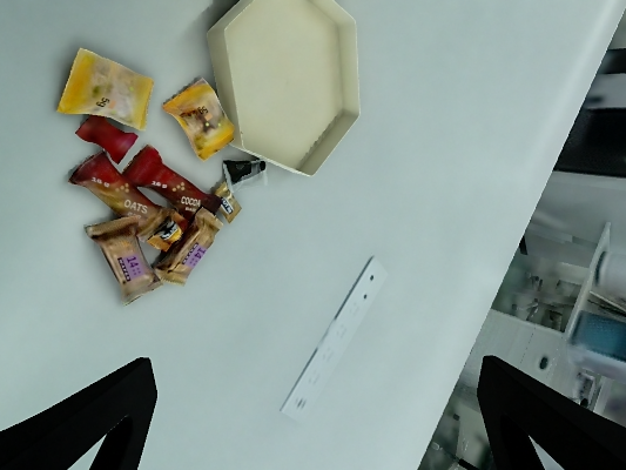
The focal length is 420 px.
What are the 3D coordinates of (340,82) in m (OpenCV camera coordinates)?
(0.036, -0.205, 0.568)

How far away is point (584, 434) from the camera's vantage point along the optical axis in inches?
2.78

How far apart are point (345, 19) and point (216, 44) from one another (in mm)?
191

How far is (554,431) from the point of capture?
79 millimetres

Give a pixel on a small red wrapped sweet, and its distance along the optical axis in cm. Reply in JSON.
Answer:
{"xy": [95, 126], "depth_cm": 36.3}

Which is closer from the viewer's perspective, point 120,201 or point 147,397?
point 147,397

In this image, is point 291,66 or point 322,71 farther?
point 322,71

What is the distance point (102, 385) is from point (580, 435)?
9.5 cm

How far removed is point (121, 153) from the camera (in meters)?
0.38

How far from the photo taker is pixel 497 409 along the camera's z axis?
0.10 m

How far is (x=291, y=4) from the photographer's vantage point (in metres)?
0.48

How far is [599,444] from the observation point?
2.65 inches

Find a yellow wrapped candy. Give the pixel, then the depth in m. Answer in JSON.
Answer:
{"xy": [210, 138], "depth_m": 0.429}

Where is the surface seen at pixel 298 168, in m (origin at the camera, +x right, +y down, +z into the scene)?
(-0.018, -0.086, 0.548)

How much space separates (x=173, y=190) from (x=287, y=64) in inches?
8.13

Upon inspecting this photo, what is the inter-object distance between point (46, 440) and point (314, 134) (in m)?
0.51

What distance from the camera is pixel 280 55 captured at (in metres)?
0.49

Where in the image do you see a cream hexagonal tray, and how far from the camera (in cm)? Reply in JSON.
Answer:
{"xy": [290, 75], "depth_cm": 50.6}

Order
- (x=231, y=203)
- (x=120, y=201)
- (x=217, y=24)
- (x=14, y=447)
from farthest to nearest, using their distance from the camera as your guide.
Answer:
(x=231, y=203) > (x=217, y=24) > (x=120, y=201) > (x=14, y=447)

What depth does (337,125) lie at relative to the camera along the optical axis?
1.882 ft
